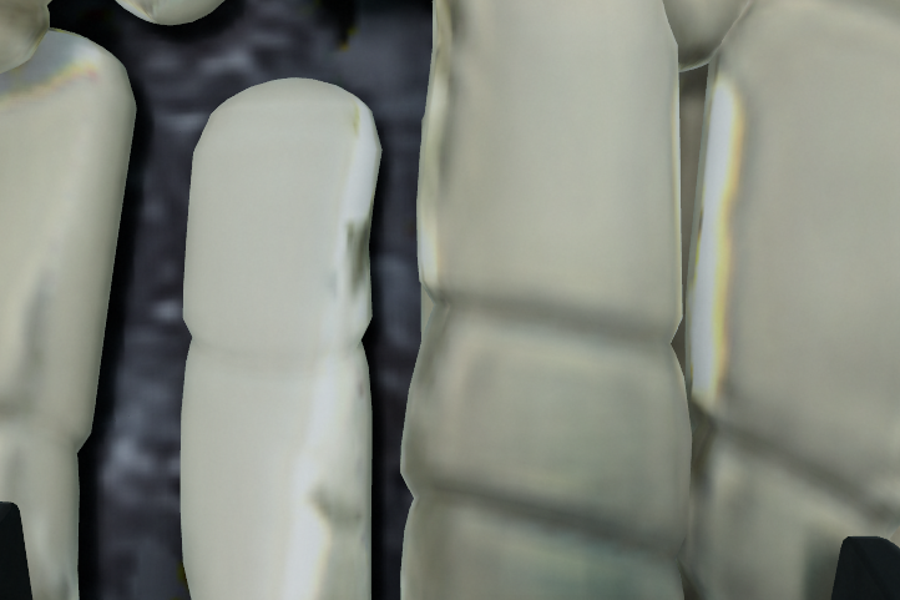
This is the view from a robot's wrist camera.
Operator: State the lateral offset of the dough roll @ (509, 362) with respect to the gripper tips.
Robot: 6 millimetres right
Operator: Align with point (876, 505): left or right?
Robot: right
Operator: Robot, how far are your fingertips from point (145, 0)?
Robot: approx. 69 millimetres
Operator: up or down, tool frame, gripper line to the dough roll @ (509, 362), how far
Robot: 6 millimetres up
